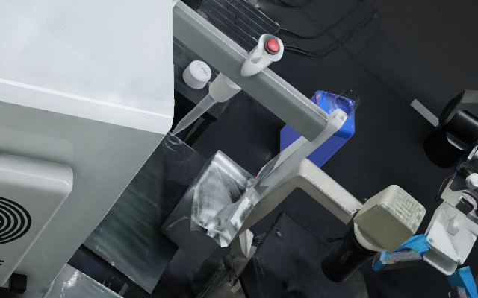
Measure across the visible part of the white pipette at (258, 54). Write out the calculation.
Physical size ≈ 3.0 cm
Edge pixels: (251, 50), (270, 63)
Apparent size = sqrt((270 - 251)^2 + (63 - 50)^2) = 23 px
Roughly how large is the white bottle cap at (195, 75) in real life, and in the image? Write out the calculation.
Physical size ≈ 4.5 cm
Edge pixels: (187, 84), (207, 64)
Apparent size = sqrt((207 - 187)^2 + (84 - 64)^2) = 28 px
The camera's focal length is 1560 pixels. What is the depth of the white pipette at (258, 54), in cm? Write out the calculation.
Depth = focal length * physical size / apparent size = 1560 * 3.0 / 23 = 203.5 cm
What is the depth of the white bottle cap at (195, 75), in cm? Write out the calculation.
Depth = focal length * physical size / apparent size = 1560 * 4.5 / 28 = 250.7 cm
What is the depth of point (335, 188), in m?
2.186
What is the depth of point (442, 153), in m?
2.804
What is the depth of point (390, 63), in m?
2.958
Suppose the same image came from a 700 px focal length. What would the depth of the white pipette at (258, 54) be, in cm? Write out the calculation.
Depth = focal length * physical size / apparent size = 700 * 3.0 / 23 = 91.3 cm
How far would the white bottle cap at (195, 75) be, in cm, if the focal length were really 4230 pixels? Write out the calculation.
Depth = focal length * physical size / apparent size = 4230 * 4.5 / 28 = 679.8 cm
